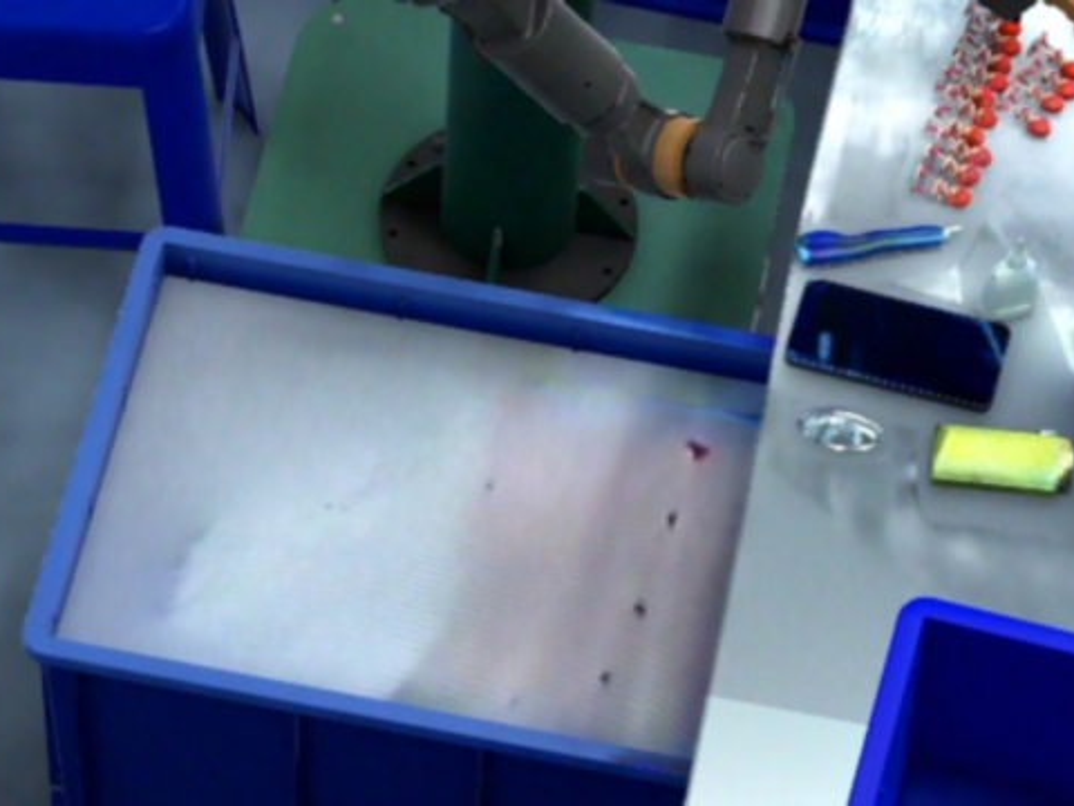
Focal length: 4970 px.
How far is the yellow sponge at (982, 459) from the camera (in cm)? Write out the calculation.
Actual size ≈ 11.4 cm
Edge pixels: (933, 454), (1073, 469)
Apparent size = √((1073 − 933)² + (469 − 454)²) = 141 px
Depth = focal length × actual size ÷ apparent size = 4970 × 11.4 ÷ 141 = 401.8 cm
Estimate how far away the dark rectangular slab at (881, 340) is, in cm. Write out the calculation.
Actual size ≈ 17.5 cm
Edge pixels: (794, 319), (1002, 371)
Apparent size = √((1002 − 794)² + (371 − 319)²) = 214 px
Depth = focal length × actual size ÷ apparent size = 4970 × 17.5 ÷ 214 = 406.4 cm
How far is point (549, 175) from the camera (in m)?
4.64
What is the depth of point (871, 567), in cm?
396.5
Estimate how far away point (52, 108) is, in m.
5.19
